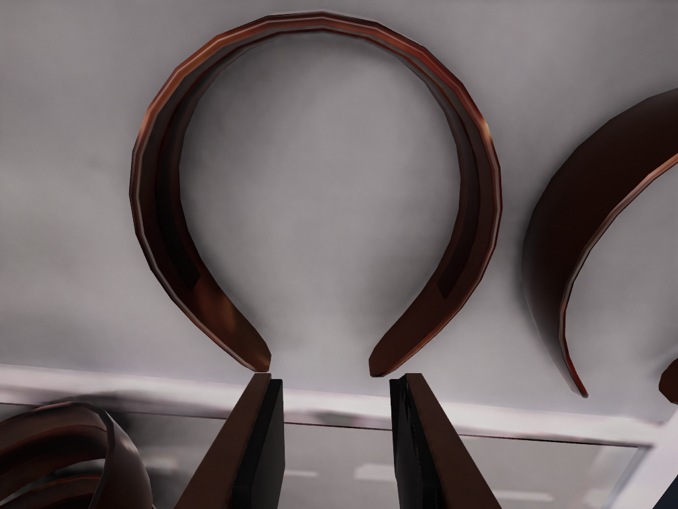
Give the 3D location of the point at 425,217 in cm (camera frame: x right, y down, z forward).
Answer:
(3.9, -1.7, 17.6)

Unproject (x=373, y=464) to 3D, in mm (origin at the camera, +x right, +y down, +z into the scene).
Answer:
(22, 133, 243)

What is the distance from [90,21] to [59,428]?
209mm

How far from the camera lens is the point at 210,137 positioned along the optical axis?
15.9cm

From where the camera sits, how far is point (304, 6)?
0.141m

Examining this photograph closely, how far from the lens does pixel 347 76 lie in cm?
15.1

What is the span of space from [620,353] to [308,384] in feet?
0.563

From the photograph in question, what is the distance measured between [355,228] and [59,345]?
0.167 meters

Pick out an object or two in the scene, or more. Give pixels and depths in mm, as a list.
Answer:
- headband (158, 197): 143 mm

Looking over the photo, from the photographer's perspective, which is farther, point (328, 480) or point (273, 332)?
point (328, 480)

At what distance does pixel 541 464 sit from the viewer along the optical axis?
0.246m

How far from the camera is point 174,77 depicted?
4.34 inches

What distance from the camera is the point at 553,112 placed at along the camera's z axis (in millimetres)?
158

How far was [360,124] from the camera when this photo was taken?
6.24 inches

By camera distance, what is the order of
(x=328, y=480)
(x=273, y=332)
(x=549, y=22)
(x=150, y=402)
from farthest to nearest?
(x=328, y=480) > (x=150, y=402) > (x=273, y=332) > (x=549, y=22)

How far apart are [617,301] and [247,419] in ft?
0.656

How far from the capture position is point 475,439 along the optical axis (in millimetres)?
236
